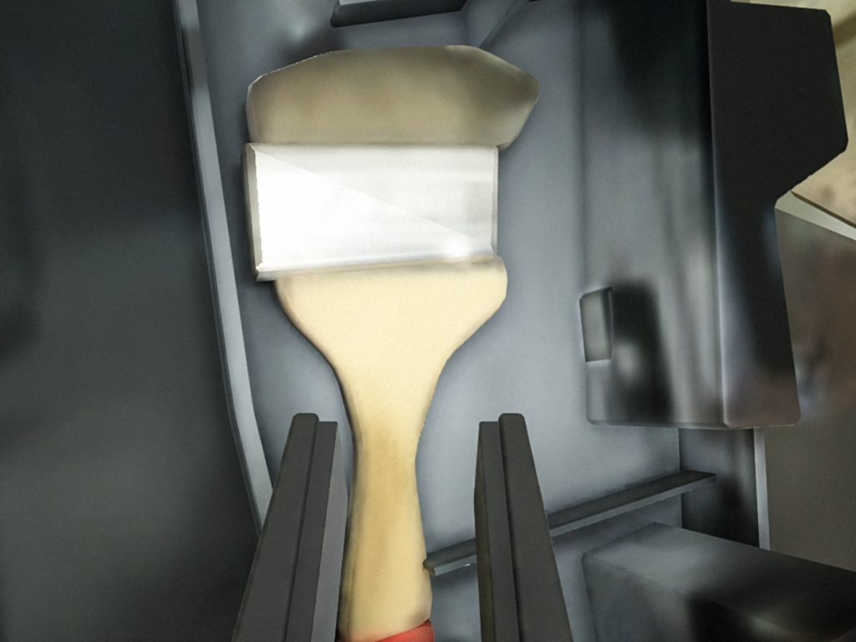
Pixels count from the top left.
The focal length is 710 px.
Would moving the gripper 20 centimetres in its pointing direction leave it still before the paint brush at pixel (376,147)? no
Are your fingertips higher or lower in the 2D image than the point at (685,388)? lower
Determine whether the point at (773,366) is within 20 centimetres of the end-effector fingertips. yes
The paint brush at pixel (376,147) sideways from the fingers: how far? left 1 centimetre
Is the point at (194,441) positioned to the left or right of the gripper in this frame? left
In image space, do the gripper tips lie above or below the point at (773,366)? below
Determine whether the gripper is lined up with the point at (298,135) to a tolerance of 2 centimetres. no
